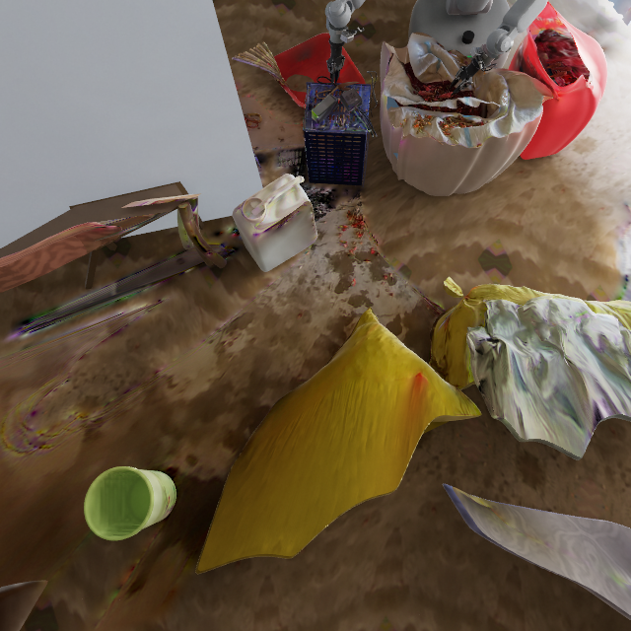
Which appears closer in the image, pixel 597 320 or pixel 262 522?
pixel 262 522

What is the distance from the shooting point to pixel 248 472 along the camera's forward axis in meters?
1.981

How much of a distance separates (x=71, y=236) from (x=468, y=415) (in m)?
1.750

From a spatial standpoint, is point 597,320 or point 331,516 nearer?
point 331,516

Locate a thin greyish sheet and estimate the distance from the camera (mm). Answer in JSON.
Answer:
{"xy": [468, 509], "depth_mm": 1899}

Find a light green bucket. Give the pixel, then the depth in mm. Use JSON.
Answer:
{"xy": [152, 499], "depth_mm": 1849}

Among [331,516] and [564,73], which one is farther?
[564,73]

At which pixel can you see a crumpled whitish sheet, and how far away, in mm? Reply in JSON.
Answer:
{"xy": [543, 385], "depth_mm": 1956}

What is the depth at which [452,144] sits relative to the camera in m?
2.110

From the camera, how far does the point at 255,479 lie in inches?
77.23

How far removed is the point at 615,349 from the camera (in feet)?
6.444

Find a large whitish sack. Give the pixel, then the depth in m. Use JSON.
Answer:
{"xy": [445, 128], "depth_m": 2.187}

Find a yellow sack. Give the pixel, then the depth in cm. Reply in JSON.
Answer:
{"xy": [455, 346], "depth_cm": 214.8}

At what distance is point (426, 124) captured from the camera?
2193 mm

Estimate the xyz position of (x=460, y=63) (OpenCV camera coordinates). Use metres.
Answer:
(0.698, -1.210, 2.303)

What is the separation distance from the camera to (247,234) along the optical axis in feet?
7.023

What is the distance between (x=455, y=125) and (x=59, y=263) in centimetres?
183.6

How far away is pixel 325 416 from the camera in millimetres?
1996

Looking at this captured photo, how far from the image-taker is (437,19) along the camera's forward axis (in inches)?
102.76

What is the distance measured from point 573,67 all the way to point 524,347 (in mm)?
1326

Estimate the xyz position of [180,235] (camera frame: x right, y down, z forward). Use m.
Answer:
(-0.682, -0.407, 2.429)

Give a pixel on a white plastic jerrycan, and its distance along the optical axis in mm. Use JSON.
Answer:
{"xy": [274, 225], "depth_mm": 2141}

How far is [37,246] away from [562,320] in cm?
214.9
